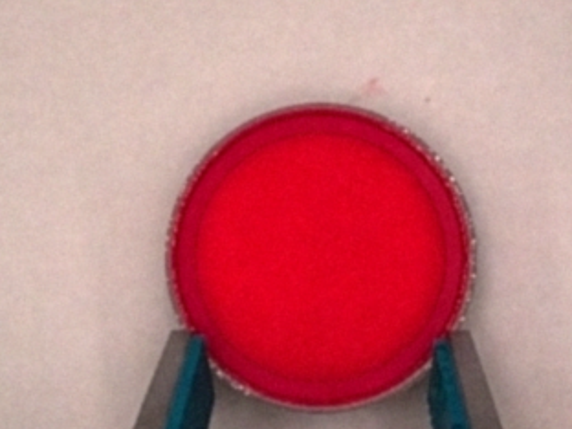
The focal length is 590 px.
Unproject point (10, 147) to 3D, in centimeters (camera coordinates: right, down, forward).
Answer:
(-8.6, -2.3, 16.9)

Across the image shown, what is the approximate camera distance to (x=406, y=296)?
0.140 meters

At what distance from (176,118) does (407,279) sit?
7.9 cm

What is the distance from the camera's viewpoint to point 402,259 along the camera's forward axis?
141 millimetres

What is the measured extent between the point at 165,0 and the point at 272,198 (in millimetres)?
74

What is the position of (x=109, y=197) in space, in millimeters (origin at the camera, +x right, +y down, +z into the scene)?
(-51, -6, 165)

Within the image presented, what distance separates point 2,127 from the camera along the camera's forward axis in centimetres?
17.0

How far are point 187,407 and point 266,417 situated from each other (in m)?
0.042

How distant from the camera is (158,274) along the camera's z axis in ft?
0.530

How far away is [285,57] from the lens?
165 mm

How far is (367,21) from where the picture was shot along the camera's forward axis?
16.4 cm

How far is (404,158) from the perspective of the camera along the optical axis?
0.145 m

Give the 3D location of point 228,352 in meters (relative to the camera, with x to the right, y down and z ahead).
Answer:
(-0.015, 0.034, 0.143)

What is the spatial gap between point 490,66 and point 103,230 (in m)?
0.121

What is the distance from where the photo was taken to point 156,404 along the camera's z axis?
0.385 ft

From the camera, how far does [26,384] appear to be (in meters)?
0.162
